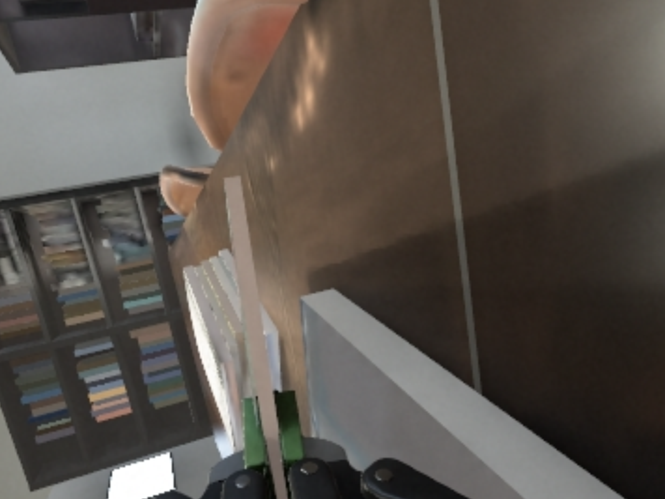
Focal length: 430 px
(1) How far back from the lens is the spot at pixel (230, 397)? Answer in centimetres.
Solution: 52.6 cm
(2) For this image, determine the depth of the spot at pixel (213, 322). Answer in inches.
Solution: 22.1 in
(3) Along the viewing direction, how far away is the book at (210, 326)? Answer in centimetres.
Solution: 55.5 cm
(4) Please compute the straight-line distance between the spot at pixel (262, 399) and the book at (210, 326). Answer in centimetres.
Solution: 45.8 cm
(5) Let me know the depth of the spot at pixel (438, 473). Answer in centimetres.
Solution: 19.5 cm
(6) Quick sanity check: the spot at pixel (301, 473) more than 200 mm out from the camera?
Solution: no
